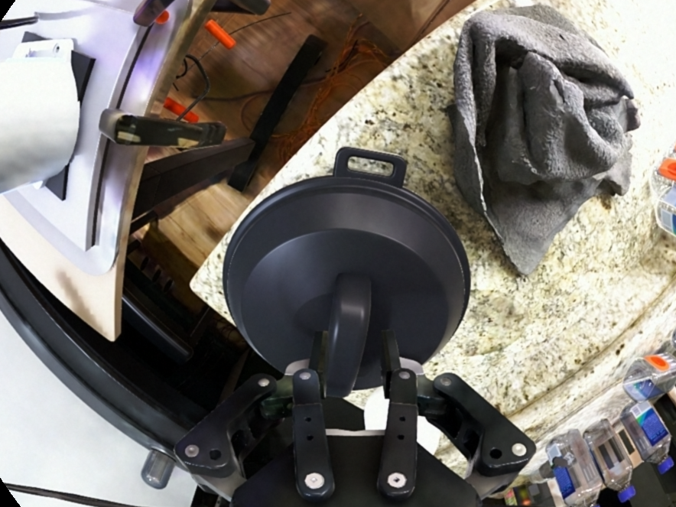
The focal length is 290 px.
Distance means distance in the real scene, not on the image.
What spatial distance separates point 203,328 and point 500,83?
4.081 ft

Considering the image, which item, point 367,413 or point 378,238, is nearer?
point 378,238

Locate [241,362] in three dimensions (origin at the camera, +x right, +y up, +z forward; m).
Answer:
(-0.535, -0.594, 1.458)

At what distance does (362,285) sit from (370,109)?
16.9cm

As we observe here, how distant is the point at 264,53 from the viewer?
92.0 centimetres

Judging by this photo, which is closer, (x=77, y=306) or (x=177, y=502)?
(x=77, y=306)

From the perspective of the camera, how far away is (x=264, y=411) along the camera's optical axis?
0.12 meters

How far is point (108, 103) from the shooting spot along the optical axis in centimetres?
19.4

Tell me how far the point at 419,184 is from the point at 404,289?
0.11 metres

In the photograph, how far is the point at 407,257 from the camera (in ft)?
0.78

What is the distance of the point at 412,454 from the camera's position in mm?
78

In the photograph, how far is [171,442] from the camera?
0.84 metres

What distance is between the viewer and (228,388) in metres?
1.32

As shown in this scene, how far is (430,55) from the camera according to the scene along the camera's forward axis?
22.8 centimetres

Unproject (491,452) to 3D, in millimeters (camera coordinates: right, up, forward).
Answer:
(55, -73, 78)

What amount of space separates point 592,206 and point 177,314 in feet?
5.65

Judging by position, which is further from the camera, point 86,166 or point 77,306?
point 77,306
